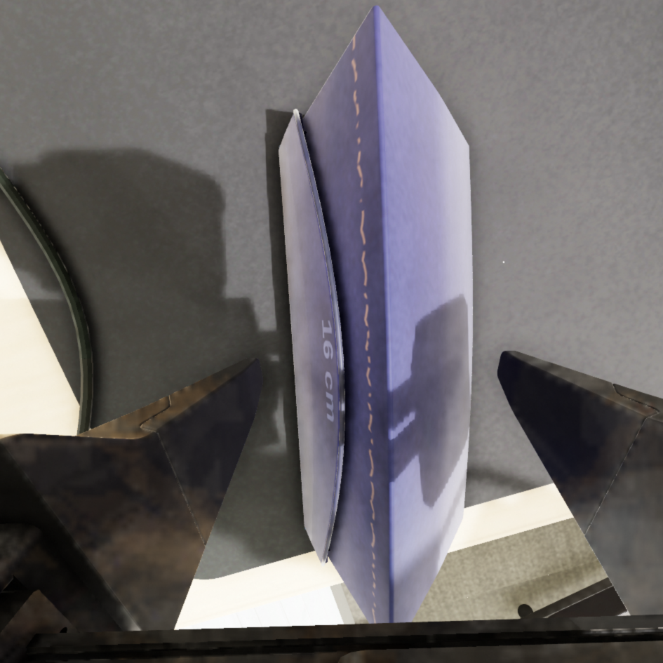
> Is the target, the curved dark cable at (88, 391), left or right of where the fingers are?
Left
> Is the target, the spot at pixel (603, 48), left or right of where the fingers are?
Right
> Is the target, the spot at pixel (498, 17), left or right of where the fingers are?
Right
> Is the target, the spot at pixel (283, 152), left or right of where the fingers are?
Left
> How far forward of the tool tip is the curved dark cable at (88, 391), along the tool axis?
Around 12 millimeters
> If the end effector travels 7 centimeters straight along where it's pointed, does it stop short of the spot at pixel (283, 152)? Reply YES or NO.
NO
